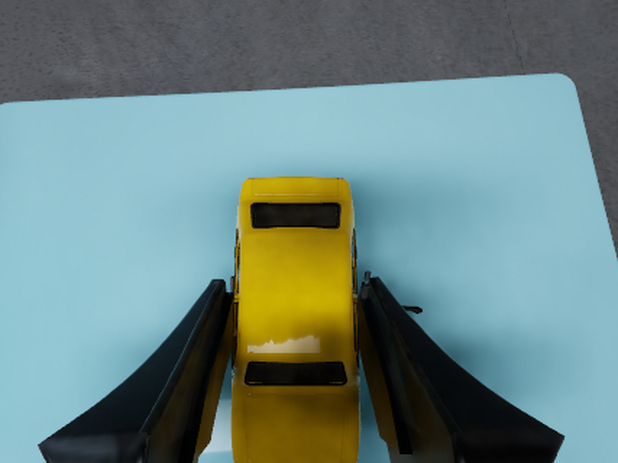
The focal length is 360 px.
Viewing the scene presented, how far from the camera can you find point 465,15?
1.048 feet

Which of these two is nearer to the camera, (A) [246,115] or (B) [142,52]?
(A) [246,115]

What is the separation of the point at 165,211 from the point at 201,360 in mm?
88

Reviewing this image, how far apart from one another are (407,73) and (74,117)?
0.822 ft

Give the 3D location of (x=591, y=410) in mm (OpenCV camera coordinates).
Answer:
(118, 75, 156)

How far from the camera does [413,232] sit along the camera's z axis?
0.169 m

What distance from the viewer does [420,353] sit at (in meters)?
0.091

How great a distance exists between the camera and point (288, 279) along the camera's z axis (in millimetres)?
112

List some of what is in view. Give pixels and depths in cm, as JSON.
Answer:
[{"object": "yellow toy car", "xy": [316, 420], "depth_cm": 11.9}]

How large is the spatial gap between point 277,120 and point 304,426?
0.134m

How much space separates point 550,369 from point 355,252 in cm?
10.6

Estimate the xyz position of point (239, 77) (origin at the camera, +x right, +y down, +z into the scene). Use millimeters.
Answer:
(-59, -129, 300)

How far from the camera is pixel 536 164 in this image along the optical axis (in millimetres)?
178

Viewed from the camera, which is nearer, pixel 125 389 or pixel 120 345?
pixel 125 389

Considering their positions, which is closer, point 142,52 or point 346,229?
point 346,229

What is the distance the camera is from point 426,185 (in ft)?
0.570

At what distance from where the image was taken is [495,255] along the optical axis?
0.168 m

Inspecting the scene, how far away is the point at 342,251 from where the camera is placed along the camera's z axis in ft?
0.381
